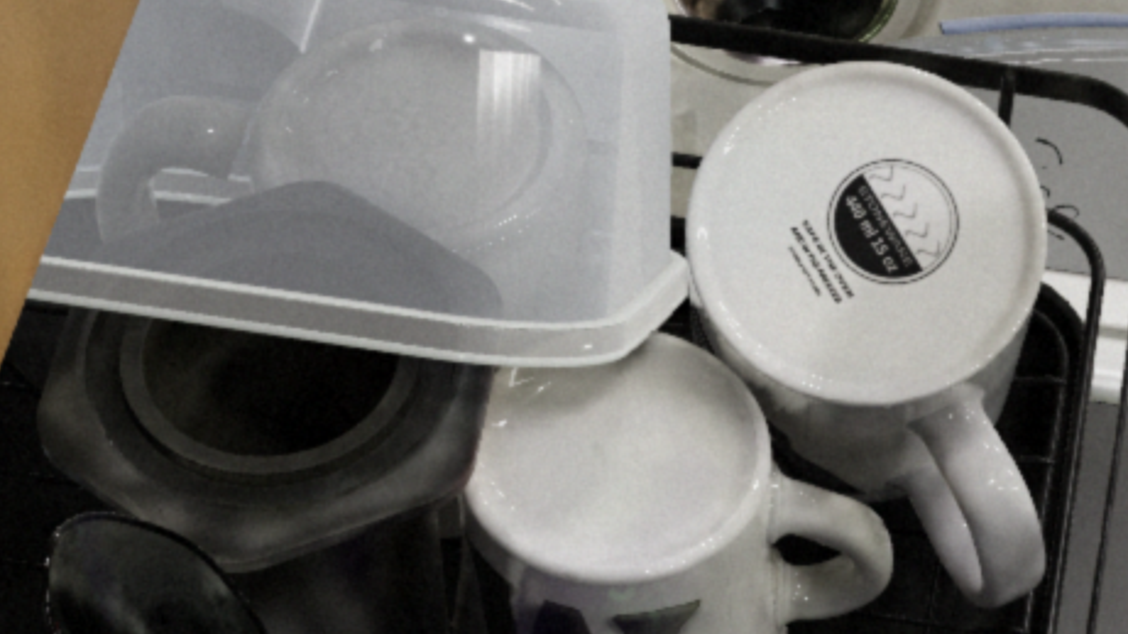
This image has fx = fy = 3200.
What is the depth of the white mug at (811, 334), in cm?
80.0
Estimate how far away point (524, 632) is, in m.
0.751
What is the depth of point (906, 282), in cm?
75.2
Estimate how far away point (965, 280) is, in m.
0.752
